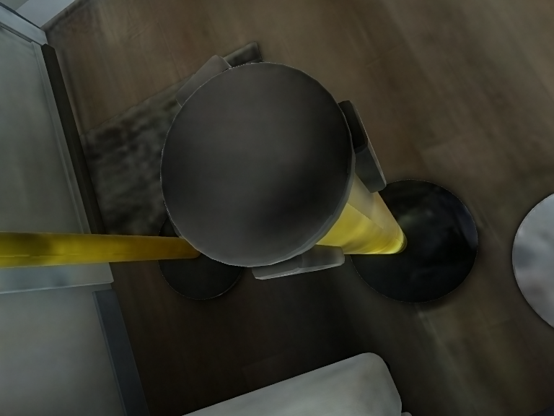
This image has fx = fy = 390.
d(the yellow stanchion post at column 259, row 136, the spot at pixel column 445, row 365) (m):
1.03
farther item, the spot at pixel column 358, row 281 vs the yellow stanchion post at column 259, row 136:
spot at pixel column 358, row 281
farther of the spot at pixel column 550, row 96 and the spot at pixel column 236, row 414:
spot at pixel column 550, row 96
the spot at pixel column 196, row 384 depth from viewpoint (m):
1.19
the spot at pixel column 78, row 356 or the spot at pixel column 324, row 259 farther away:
spot at pixel column 78, row 356
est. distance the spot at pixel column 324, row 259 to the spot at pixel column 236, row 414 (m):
0.80
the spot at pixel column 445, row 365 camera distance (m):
0.96
